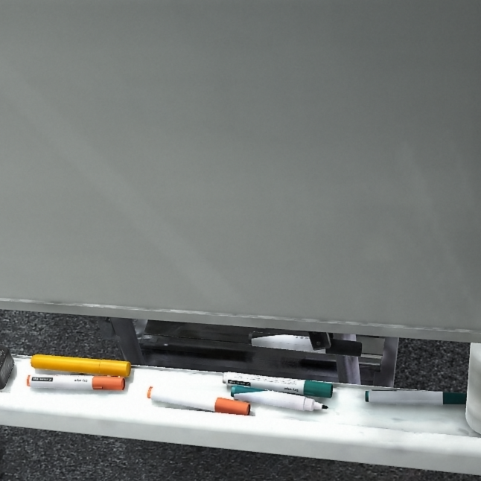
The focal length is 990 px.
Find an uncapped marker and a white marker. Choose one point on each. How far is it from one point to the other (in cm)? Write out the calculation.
Uncapped marker: pixel (267, 398), depth ≈ 123.9 cm
White marker: pixel (174, 397), depth ≈ 126.4 cm
Difference in the image plane ≈ 11.7 cm
Depth difference = 126.4 - 123.9 = 2.5 cm
Straight-line distance = √(difference in the image plane² + depth difference²) = √(11.7² + 2.5²) = 12.0 cm
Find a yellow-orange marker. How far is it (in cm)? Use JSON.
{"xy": [38, 359], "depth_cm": 134.3}
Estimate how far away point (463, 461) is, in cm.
114.8
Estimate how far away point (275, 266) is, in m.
0.986
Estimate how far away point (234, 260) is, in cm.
99.2
